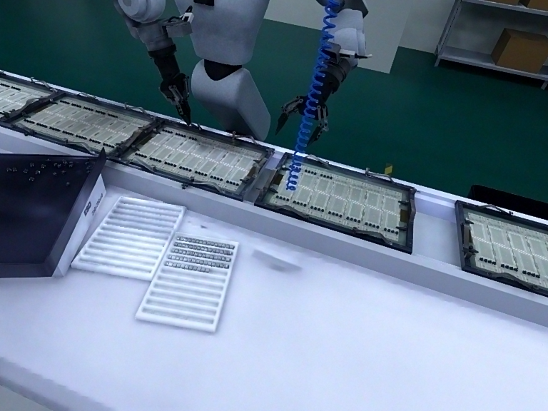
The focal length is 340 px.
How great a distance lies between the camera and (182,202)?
2.728 ft

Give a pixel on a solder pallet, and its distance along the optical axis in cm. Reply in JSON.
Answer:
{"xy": [463, 210], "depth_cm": 86.8}

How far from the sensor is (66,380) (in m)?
0.530

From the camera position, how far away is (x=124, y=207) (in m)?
0.817

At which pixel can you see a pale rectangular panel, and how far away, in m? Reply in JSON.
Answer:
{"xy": [147, 152], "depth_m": 0.909}

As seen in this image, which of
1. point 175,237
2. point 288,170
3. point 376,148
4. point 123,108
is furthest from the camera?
point 376,148

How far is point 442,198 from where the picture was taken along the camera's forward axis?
89.6cm

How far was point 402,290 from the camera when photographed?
0.728 meters

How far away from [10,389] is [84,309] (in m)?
0.161

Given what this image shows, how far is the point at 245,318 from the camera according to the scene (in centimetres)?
64.0

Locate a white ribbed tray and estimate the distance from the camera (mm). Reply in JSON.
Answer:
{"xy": [146, 223], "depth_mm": 787}

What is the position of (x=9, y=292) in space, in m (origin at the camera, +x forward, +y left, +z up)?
(0.630, 0.493, -0.162)

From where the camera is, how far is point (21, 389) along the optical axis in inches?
20.26

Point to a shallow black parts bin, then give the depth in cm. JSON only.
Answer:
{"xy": [39, 204], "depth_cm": 71.3}

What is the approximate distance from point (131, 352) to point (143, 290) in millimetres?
122

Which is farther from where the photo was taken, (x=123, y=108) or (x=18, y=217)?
(x=123, y=108)

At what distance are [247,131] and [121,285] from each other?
0.872 metres

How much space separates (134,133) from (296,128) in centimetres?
179.6

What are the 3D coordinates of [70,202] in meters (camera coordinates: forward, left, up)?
(0.727, 0.437, 0.007)

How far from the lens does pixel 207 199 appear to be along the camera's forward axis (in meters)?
0.796

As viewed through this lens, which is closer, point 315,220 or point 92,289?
point 92,289
